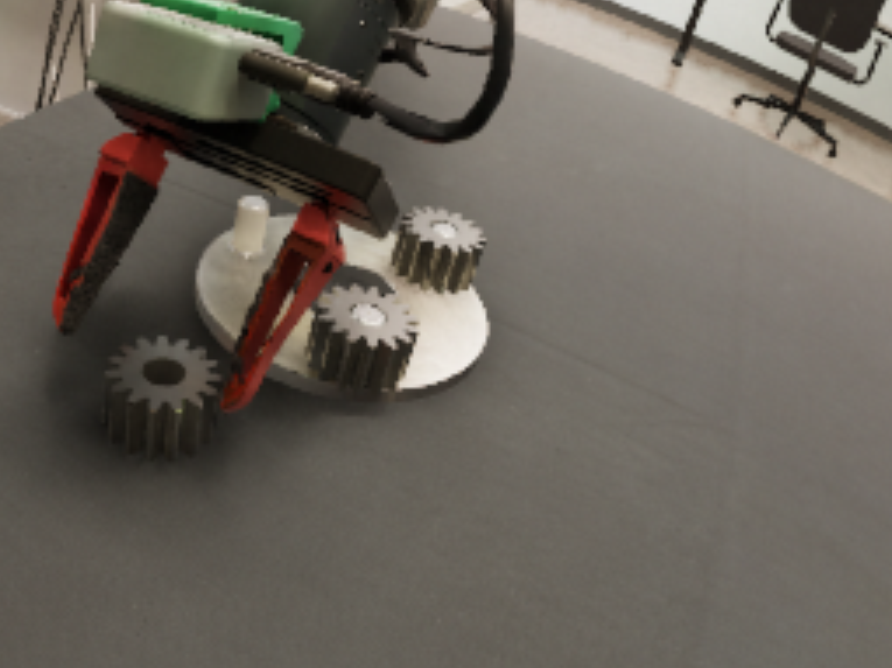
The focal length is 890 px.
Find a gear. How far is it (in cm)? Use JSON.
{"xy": [330, 330], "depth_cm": 33.9}
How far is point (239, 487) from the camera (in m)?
0.313
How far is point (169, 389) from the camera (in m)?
0.307
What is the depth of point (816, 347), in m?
0.490
